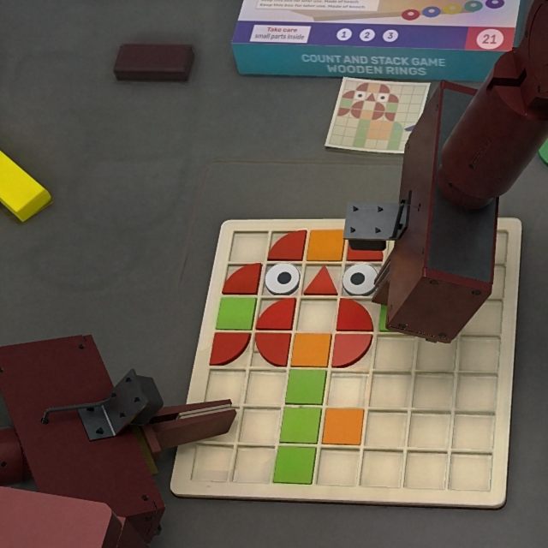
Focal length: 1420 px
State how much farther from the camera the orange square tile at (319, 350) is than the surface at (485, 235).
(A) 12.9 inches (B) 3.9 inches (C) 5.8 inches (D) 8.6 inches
(C) 5.8 inches
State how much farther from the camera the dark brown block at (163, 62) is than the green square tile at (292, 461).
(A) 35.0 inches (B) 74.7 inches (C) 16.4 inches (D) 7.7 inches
(D) 7.7 inches
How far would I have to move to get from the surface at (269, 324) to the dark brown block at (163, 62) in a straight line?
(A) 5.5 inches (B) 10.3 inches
(B) 10.3 inches
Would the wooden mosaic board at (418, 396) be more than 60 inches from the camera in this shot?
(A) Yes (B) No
(B) No
